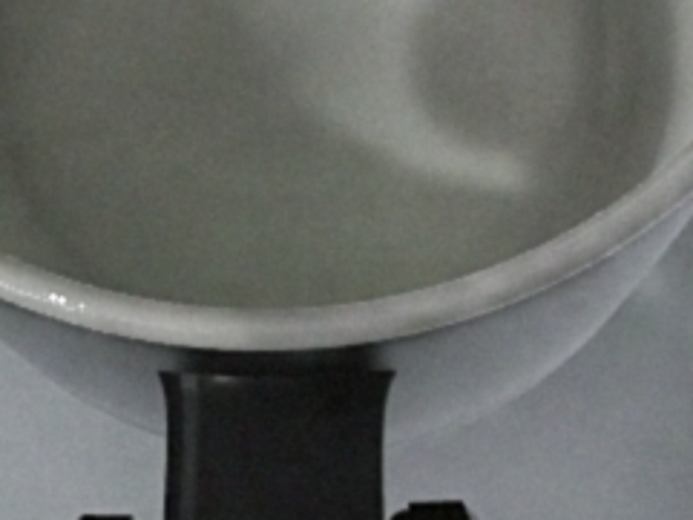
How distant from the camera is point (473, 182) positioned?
0.583ft

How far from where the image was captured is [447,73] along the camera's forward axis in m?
0.180

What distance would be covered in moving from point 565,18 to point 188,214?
0.167 ft

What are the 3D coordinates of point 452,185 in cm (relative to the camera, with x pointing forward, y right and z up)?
(17.8, 1.3, 0.9)

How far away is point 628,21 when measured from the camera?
0.178m

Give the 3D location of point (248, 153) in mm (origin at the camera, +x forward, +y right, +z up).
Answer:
(178, -12, 13)

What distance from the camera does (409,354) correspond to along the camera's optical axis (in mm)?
100

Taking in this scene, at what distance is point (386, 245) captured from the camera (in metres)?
0.177

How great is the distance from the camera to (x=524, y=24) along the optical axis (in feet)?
0.593

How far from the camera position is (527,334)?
11.1 centimetres

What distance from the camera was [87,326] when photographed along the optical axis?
0.298 ft

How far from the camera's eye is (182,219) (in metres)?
0.177

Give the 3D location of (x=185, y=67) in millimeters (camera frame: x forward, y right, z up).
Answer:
(180, -19, 23)
